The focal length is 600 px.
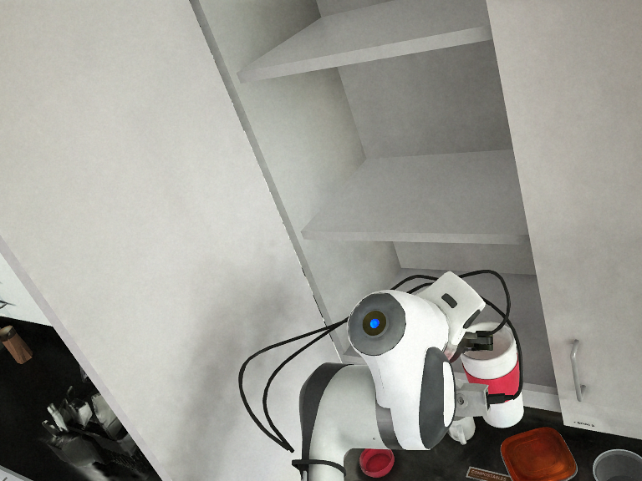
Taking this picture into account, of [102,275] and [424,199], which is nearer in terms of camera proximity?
[102,275]

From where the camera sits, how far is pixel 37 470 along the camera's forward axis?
2.082 metres

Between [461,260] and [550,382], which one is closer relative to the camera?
[550,382]

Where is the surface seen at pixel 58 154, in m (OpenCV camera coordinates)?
(-0.290, -0.095, 0.667)

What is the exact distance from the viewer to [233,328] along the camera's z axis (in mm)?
925

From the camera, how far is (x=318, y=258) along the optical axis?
3.830 feet

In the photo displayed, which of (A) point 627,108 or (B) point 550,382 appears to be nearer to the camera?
(A) point 627,108

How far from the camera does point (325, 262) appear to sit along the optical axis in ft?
3.891

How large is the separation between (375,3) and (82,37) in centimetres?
57.0

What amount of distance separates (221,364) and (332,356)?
361mm

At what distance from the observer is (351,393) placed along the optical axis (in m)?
0.671

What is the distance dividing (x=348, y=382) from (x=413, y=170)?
0.600 m

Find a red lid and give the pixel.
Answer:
(385, 459)

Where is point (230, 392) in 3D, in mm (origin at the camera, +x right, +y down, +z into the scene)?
(-137, 229, 906)

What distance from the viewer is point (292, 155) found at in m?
1.095

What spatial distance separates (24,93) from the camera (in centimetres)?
63.5

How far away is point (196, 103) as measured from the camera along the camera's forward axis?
885 mm

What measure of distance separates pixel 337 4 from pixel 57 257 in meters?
0.732
